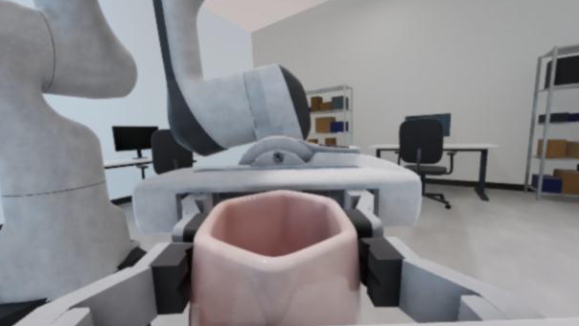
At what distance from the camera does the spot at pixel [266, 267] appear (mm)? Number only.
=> 58
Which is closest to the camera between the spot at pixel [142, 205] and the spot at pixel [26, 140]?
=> spot at pixel [142, 205]
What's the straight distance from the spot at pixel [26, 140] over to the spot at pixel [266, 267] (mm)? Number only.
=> 381
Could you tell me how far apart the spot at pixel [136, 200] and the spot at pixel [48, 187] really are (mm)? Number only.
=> 256
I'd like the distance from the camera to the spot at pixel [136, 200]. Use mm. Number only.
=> 135
